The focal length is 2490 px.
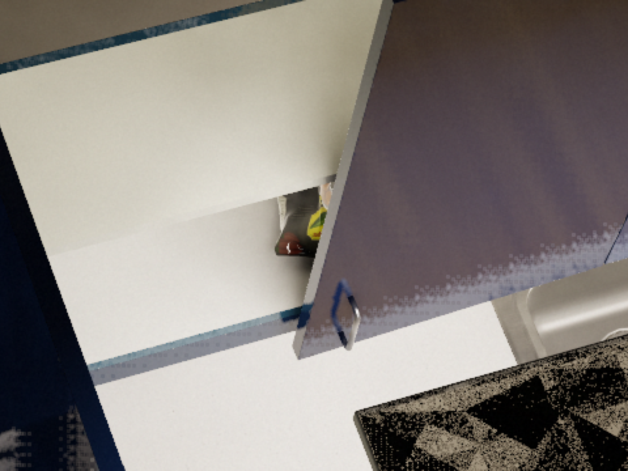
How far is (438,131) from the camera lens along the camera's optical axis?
2.714 metres

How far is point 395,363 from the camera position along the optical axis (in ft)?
12.464

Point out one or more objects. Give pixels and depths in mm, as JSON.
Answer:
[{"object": "cabinet door", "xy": [13, 351], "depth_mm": 2462}]

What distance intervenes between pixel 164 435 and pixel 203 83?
38.35 inches

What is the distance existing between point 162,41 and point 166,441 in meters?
0.980

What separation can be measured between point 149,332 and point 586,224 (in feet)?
1.845

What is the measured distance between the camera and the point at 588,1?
8.450ft

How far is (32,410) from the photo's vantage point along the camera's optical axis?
2450mm

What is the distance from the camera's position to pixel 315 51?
289.0cm

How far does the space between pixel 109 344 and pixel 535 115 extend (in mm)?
628

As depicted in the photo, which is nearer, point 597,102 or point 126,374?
point 597,102

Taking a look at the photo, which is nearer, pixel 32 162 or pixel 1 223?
pixel 1 223

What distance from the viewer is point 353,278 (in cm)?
298.4

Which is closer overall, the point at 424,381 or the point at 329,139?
the point at 329,139

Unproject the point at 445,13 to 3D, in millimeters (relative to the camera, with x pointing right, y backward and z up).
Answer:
(131, -2479, 221)

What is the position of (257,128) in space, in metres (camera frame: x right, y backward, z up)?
(-0.065, -2.832, 0.121)

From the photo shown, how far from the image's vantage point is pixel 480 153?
2807mm

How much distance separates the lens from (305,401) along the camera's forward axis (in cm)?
375.2
